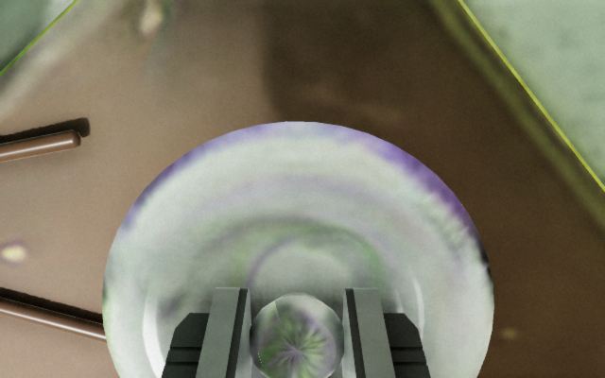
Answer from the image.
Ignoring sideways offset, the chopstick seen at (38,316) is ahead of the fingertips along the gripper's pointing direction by 8.9cm.
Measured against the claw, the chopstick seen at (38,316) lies left.
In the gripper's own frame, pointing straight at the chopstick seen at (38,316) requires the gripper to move down.
